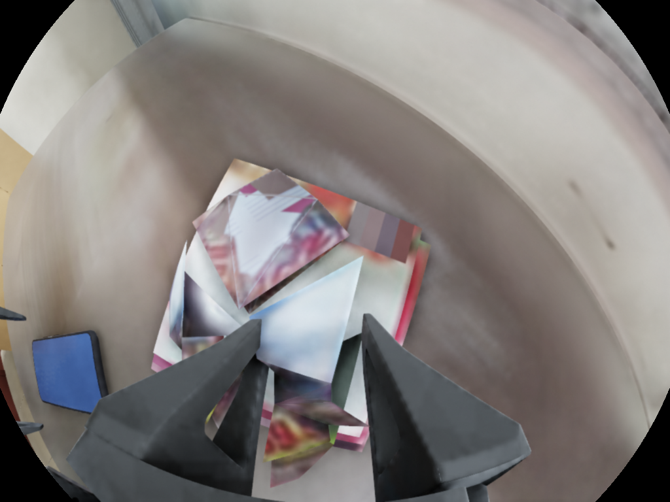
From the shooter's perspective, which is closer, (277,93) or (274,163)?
(274,163)

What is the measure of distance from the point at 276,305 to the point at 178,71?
1.129ft

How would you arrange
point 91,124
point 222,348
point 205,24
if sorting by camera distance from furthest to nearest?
1. point 205,24
2. point 91,124
3. point 222,348

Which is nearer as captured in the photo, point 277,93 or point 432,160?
point 432,160

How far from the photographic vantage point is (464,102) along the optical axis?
0.16 metres

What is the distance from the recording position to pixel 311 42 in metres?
0.22

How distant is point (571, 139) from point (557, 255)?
3.79 inches

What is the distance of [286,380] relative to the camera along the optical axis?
0.09m

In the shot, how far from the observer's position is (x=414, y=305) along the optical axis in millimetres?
136

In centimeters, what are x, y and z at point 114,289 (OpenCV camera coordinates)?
(-17.9, 3.1, 14.4)

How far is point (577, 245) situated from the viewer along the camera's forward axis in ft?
0.48

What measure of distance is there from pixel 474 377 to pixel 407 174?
14.7 centimetres

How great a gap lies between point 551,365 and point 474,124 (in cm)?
20.3

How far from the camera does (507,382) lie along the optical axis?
0.411 ft

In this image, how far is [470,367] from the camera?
0.427 feet

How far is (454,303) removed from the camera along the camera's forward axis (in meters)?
0.14

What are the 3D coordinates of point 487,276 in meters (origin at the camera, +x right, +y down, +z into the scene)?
(0.103, 0.017, 0.147)
